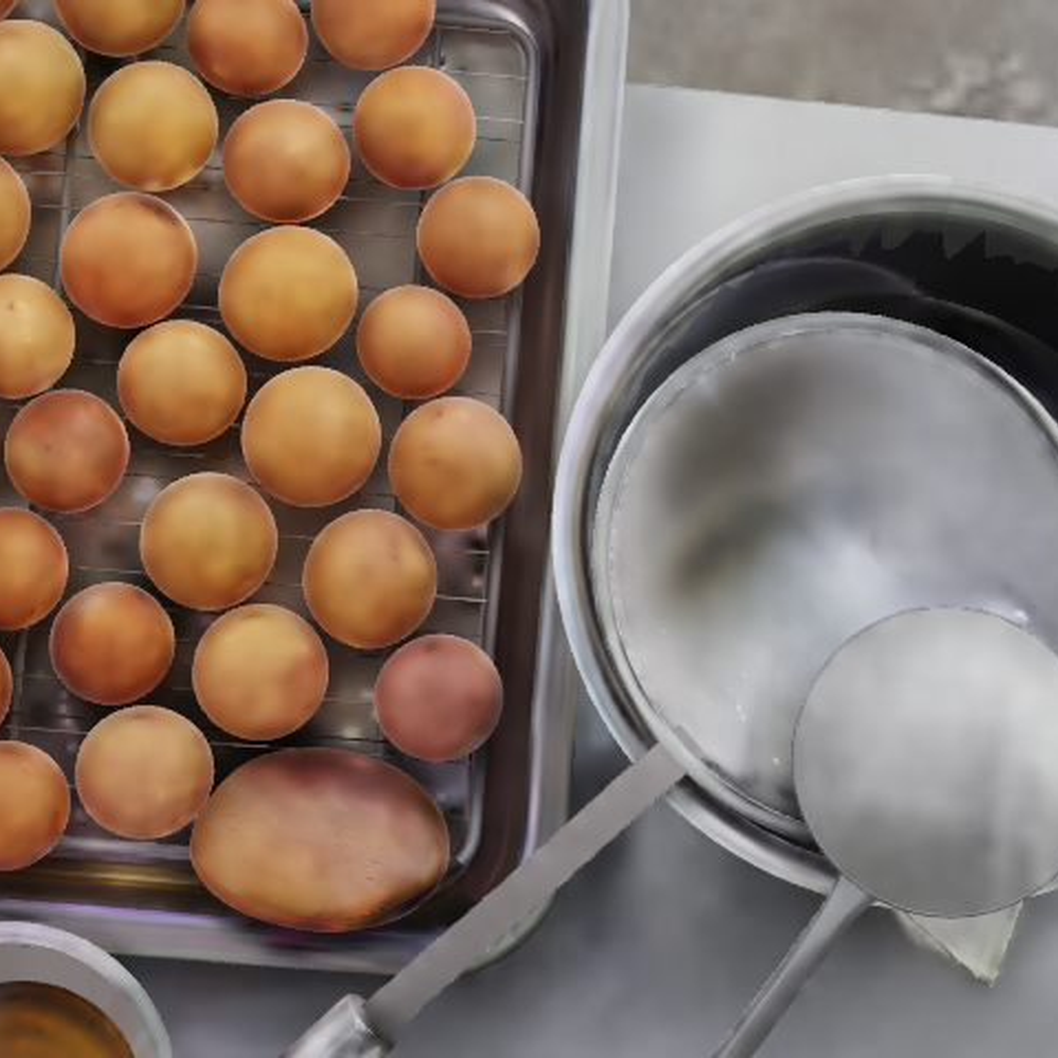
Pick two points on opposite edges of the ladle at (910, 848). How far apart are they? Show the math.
True size ≈ 6.9 cm
Edges: (804, 822), (1048, 883)
Size in the image = √((1048 − 804)² + (883 − 822)²) = 252 px
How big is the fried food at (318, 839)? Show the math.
True size ≈ 7.3 cm
Edges: (199, 815), (447, 865)
Size in the image = √((447 − 199)² + (865 − 815)²) = 253 px
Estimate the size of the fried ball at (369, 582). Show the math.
True size ≈ 4.0 cm
Edges: (369, 509), (369, 647)
Size in the image = 647 − 509 = 138 px
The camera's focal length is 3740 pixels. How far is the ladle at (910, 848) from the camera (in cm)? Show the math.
Depth = focal length × true size / size in the image = 3740 × 6.9 / 252 = 102.4 cm
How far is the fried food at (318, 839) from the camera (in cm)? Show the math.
Depth = focal length × true size / size in the image = 3740 × 7.3 / 253 = 107.9 cm
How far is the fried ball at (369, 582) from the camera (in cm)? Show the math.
Depth = focal length × true size / size in the image = 3740 × 4.0 / 138 = 108.4 cm
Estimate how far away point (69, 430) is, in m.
1.081
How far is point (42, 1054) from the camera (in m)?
1.092
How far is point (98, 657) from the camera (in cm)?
107.0
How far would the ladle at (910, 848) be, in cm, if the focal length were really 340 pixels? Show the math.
Depth = focal length × true size / size in the image = 340 × 6.9 / 252 = 9.3 cm
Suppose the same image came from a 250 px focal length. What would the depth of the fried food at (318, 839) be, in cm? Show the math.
Depth = focal length × true size / size in the image = 250 × 7.3 / 253 = 7.2 cm
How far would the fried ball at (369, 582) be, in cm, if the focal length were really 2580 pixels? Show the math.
Depth = focal length × true size / size in the image = 2580 × 4.0 / 138 = 74.8 cm
